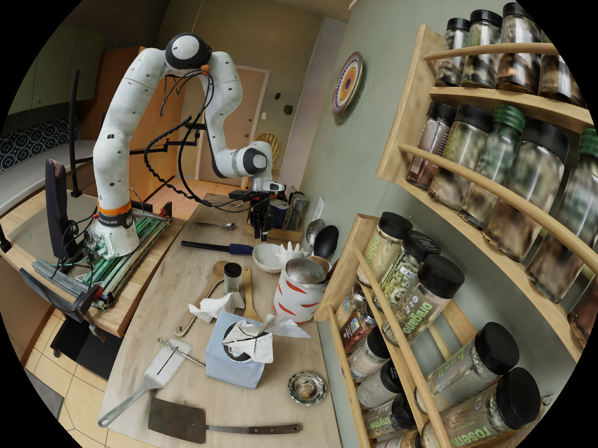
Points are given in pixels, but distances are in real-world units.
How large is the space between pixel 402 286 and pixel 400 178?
0.451 feet

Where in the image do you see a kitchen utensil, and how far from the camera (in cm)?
(190, 423), 25.3 cm

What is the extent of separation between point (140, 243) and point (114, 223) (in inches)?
6.53

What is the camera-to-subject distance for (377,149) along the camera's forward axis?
446 mm

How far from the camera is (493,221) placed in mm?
119

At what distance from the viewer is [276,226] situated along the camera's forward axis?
3.074ft

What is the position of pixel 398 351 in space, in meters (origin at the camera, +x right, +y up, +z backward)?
(0.115, -0.147, -0.198)

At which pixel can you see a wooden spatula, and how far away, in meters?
(250, 311), 0.577 meters

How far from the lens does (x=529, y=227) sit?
3.54 inches

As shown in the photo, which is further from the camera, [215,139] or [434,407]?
[215,139]

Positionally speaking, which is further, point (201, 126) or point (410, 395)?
point (201, 126)

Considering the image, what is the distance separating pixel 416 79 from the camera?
193 mm

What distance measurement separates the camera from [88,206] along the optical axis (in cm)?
69.9

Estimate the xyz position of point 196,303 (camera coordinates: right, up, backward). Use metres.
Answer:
(-0.294, -0.227, -0.539)

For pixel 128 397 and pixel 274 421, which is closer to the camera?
pixel 128 397

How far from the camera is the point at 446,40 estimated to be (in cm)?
14.6

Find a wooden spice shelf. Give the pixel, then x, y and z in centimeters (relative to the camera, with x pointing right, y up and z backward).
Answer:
[359,230], at (8.4, -0.9, -29.2)

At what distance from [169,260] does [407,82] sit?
797 mm

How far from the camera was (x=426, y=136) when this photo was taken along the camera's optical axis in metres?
0.205

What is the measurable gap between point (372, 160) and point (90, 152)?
7.339 ft
